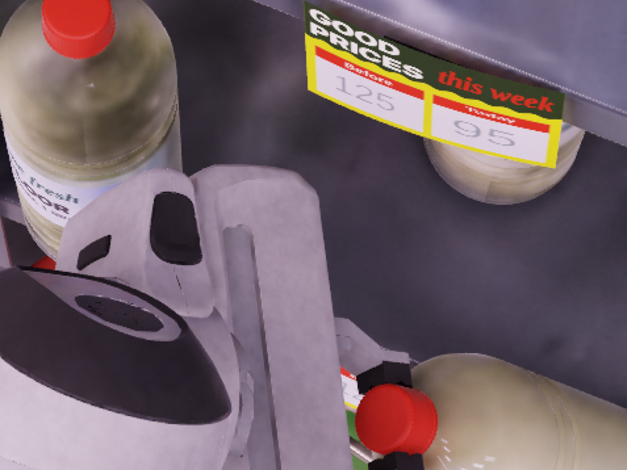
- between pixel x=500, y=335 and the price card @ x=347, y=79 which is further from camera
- pixel x=500, y=335
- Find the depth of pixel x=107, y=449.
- 3.1ft
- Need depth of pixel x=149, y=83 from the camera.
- 4.1ft
